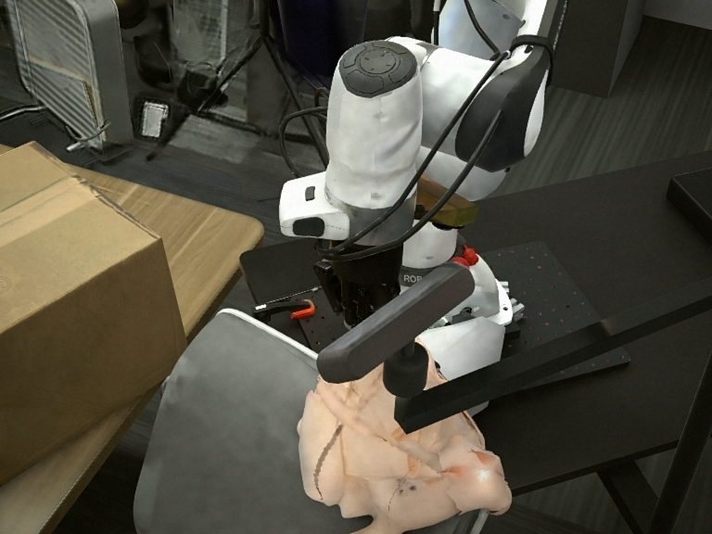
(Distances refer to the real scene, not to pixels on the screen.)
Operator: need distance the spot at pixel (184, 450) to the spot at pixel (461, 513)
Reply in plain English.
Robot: 39.3 centimetres
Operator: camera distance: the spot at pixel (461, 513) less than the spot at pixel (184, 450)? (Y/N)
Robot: Y.
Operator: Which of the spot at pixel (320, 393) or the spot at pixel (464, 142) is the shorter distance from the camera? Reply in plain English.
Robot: That would be the spot at pixel (464, 142).
